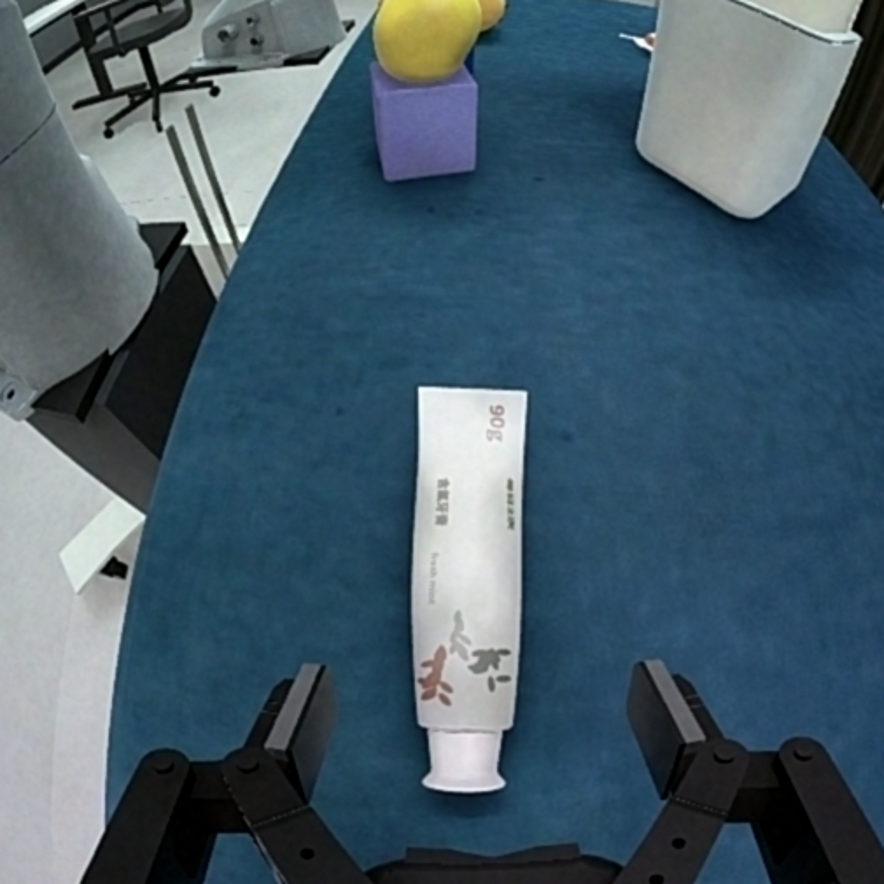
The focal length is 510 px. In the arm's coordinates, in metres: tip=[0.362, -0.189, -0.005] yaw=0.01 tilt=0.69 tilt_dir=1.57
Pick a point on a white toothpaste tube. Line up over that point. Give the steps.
White toothpaste tube: pixel (450, 597)
Going straight down, the gripper lands at: (478, 682)
Error right in the image ~ -0.010 m
Error up in the image ~ 0.033 m
Image right, in the arm's axes = (cos(yaw), sin(yaw)) = (cos(0.01), sin(0.01)) = (1.000, 0.010)
Image up, in the arm's axes = (-sin(yaw), cos(yaw)) = (-0.010, 1.000)
Move = error right * image right + error up * image up = -0.010 * (1.000, 0.010) + 0.033 * (-0.010, 1.000) = (-0.010, 0.033) m
Target = tip + move = (0.362, -0.189) + (-0.010, 0.033) = (0.352, -0.156) m
Distance to move = sqrt((-0.010)**2 + 0.033**2) = 0.034 m
Lined up already (within 0.02 m)? 0.034 >= 0.02, so no
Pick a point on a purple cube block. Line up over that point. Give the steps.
Purple cube block: pixel (413, 112)
Going straight down, the gripper lands at: (478, 682)
Error right in the image ~ -0.042 m
Error up in the image ~ 0.331 m
Image right, in the arm's axes = (cos(yaw), sin(yaw)) = (cos(0.01), sin(0.01)) = (1.000, 0.010)
Image up, in the arm's axes = (-sin(yaw), cos(yaw)) = (-0.010, 1.000)
Move = error right * image right + error up * image up = -0.042 * (1.000, 0.010) + 0.331 * (-0.010, 1.000) = (-0.045, 0.331) m
Target = tip + move = (0.362, -0.189) + (-0.045, 0.331) = (0.317, 0.142) m
Distance to move = sqrt((-0.045)**2 + 0.331**2) = 0.334 m
Lined up already (within 0.02 m)? 0.334 >= 0.02, so no
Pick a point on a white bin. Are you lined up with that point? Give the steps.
White bin: pixel (786, 55)
Going straight down, the gripper lands at: (478, 682)
Error right in the image ~ 0.199 m
Error up in the image ~ 0.304 m
Image right, in the arm's axes = (cos(yaw), sin(yaw)) = (cos(0.01), sin(0.01)) = (1.000, 0.010)
Image up, in the arm's axes = (-sin(yaw), cos(yaw)) = (-0.010, 1.000)
Move = error right * image right + error up * image up = 0.199 * (1.000, 0.010) + 0.304 * (-0.010, 1.000) = (0.196, 0.306) m
Target = tip + move = (0.362, -0.189) + (0.196, 0.306) = (0.558, 0.117) m
Distance to move = sqrt(0.196**2 + 0.306**2) = 0.363 m
Lined up (within 0.02 m)? 0.363 >= 0.02, so no
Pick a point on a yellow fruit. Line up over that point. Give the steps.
Yellow fruit: pixel (413, 11)
Going straight down, the gripper lands at: (478, 682)
Error right in the image ~ -0.040 m
Error up in the image ~ 0.335 m
Image right, in the arm's axes = (cos(yaw), sin(yaw)) = (cos(0.01), sin(0.01)) = (1.000, 0.010)
Image up, in the arm's axes = (-sin(yaw), cos(yaw)) = (-0.010, 1.000)
Move = error right * image right + error up * image up = -0.040 * (1.000, 0.010) + 0.335 * (-0.010, 1.000) = (-0.043, 0.335) m
Target = tip + move = (0.362, -0.189) + (-0.043, 0.335) = (0.319, 0.146) m
Distance to move = sqrt((-0.043)**2 + 0.335**2) = 0.338 m
Lined up already (within 0.02 m)? 0.338 >= 0.02, so no
